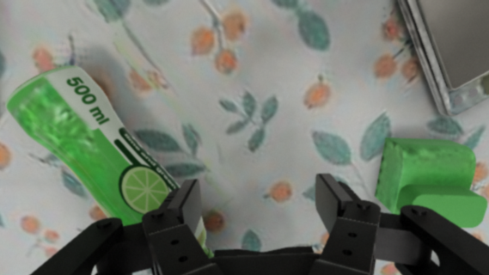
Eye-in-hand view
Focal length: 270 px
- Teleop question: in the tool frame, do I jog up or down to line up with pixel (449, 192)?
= down
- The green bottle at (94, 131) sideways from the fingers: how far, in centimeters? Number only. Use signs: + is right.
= -12.1
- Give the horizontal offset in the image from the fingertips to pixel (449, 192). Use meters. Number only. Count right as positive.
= 0.154
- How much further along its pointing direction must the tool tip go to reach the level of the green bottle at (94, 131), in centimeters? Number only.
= 6.0
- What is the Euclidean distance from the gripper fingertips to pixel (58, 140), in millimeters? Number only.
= 154
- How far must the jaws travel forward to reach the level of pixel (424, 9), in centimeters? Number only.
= 9.0
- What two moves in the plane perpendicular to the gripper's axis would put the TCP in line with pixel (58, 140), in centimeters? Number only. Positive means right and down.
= [-14.4, -1.8]
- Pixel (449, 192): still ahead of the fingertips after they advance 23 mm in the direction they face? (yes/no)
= yes
